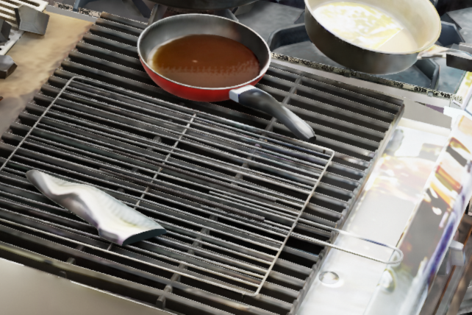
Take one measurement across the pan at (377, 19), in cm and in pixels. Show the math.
Actual size: about 19.4 cm
Edge pixels: (304, 19), (440, 19)
Apparent size = 440 - 304 = 136 px
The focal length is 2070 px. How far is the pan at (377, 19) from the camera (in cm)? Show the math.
Distance = focal length * actual size / apparent size = 2070 * 19.4 / 136 = 295.3 cm
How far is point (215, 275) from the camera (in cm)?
254.5
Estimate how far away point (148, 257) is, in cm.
256.8
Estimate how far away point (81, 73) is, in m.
2.873
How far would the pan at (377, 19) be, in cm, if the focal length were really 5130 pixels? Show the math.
Distance = focal length * actual size / apparent size = 5130 * 19.4 / 136 = 731.8 cm
